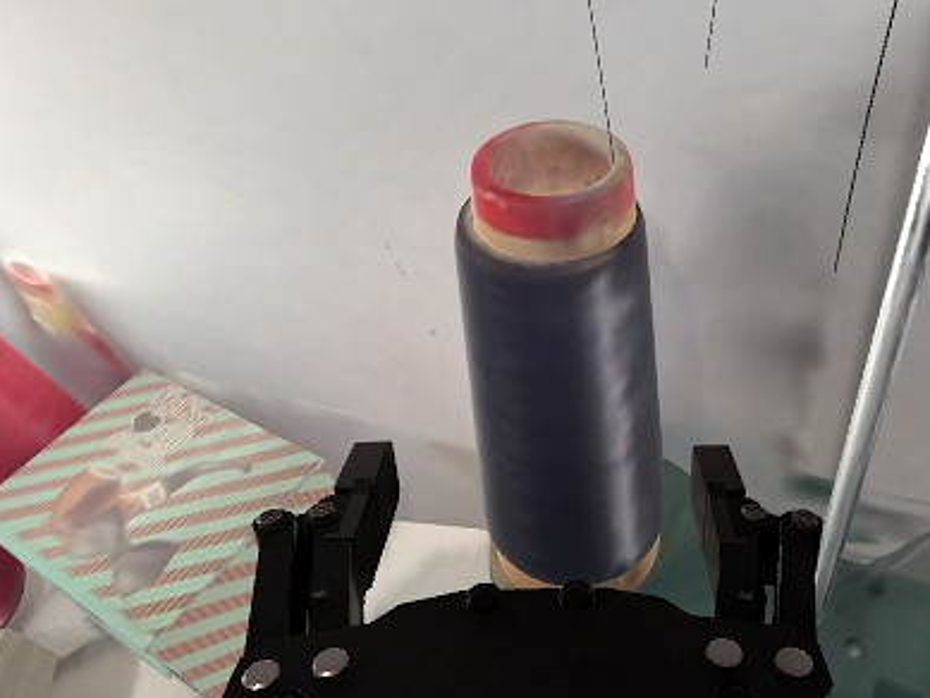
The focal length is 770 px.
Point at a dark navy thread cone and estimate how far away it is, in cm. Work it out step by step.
Position in the image: (536, 398)
Endpoints: (466, 364), (654, 349)
Apparent size = √((654 − 466)² + (364 − 349)²) = 189 px
Physical size ≈ 5.4 cm
Distance from the camera = focal length × physical size ÷ apparent size = 770 × 5.4 ÷ 189 = 22.0 cm
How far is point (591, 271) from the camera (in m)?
0.184
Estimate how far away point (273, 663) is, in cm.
11.7
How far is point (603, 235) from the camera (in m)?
0.183
